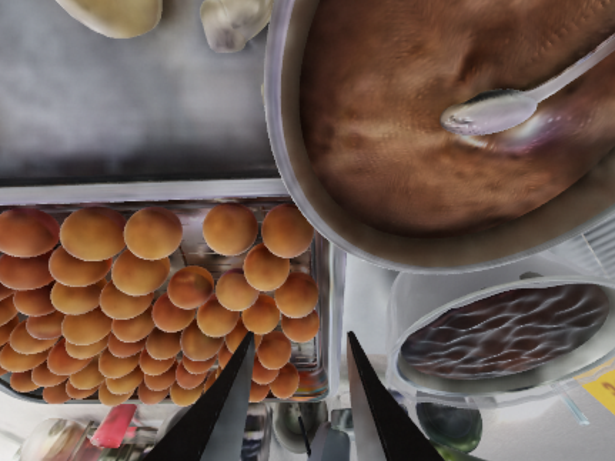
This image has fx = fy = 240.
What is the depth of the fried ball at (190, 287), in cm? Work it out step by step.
Physical size ≈ 3.5 cm
Opposite edges: (175, 272), (205, 302)
Apparent size = √((205 − 175)² + (302 − 272)²) = 42 px
Depth = focal length × physical size / apparent size = 240 × 3.5 / 42 = 20.0 cm
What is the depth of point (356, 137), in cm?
11.4
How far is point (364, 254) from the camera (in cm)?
13.3
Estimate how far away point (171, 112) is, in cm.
16.2
